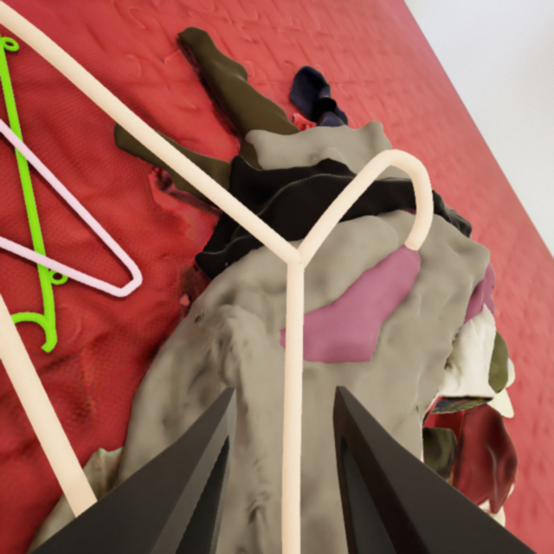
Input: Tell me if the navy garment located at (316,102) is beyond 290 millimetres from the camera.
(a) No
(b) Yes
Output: b
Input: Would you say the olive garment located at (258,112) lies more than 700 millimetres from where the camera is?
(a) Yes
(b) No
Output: b
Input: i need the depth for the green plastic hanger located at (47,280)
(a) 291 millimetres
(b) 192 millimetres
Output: a
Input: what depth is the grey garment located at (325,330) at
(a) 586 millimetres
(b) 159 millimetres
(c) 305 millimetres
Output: c
